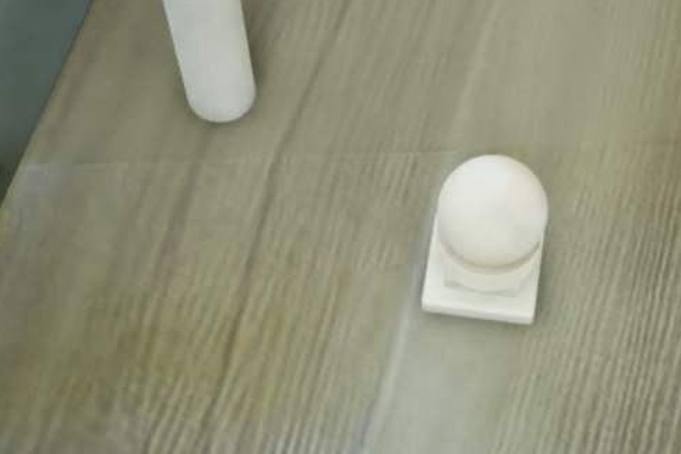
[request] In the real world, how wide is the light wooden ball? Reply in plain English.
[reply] Just about 1.6 inches.
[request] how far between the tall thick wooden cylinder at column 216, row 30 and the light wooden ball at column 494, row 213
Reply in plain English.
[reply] Around 5.2 inches, point to point.
